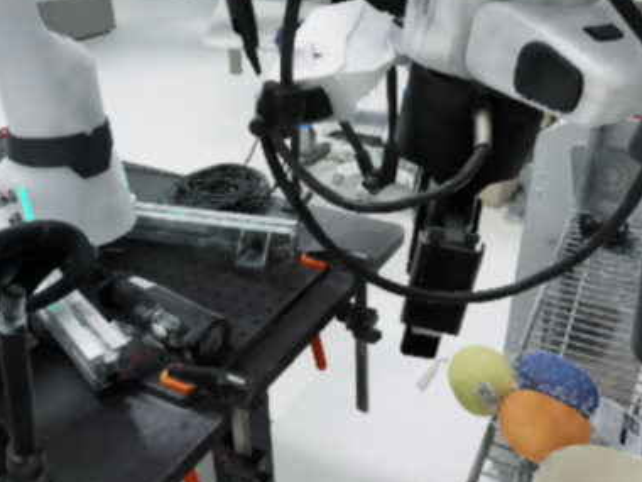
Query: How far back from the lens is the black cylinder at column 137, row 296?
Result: 27.7 in
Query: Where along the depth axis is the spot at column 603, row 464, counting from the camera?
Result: 21.3 in
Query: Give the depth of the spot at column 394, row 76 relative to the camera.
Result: 33.1 in
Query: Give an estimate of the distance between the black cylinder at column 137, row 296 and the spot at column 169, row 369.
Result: 4.7 in
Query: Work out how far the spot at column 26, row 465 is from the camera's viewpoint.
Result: 17.0 in
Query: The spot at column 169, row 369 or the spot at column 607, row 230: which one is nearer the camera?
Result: the spot at column 607, row 230
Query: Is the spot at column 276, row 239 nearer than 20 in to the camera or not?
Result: no
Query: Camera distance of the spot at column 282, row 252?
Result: 33.0 in
